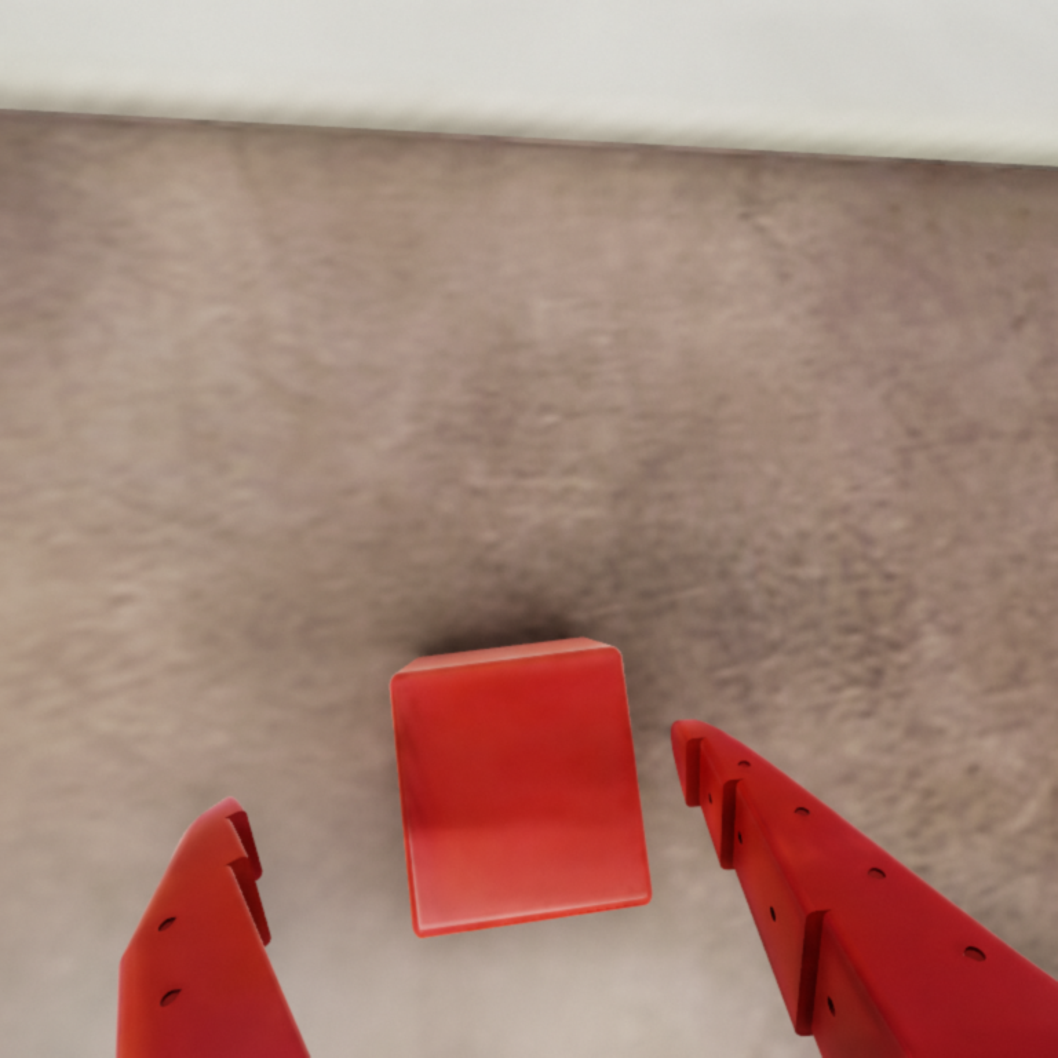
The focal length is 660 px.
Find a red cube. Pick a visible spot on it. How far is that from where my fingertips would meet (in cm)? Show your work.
Where the fingertips would meet: at (561, 739), depth ≈ 10.3 cm
Red cube: at (507, 824), depth ≈ 9.7 cm
Forward = object depth − fingertip depth = 9.7 − 10.3 = -0.6 cm
Right of the fingertips ≈ -0.8 cm
Down from the fingertips ≈ 1.1 cm
Distance = √(forward² + right² + down²) = √((-0.6)² + (-0.8)² + 1.1²) = 1.5 cm
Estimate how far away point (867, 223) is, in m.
0.15
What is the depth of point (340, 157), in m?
0.15
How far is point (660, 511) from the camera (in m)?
0.14
